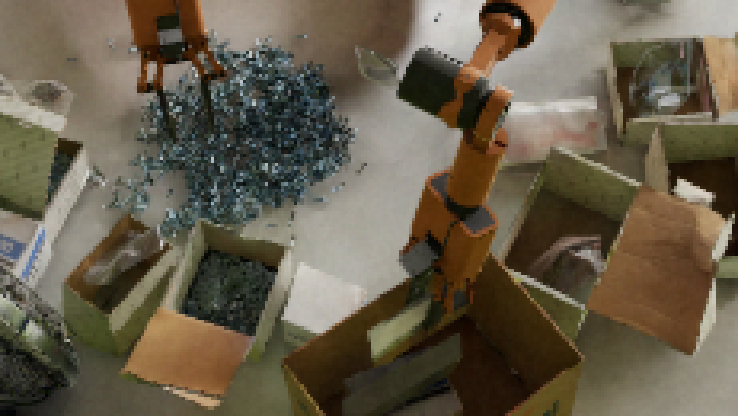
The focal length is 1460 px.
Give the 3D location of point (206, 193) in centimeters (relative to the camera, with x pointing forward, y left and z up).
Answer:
(197.7, 21.6, 1.9)

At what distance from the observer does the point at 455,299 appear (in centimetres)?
153.8

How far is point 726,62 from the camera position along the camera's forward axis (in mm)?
1998

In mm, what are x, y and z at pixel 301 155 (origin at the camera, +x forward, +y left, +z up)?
(2002, 90, 71)

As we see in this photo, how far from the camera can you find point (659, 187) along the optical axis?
1907mm

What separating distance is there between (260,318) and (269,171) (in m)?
0.26

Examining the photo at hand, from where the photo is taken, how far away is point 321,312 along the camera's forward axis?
1.82 metres

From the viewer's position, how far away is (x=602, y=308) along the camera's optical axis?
1.78 m

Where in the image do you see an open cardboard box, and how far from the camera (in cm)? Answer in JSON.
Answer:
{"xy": [646, 251], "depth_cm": 180.9}

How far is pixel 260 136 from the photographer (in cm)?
201.6

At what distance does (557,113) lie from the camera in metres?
2.01

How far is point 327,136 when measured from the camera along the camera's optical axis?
2.01 m
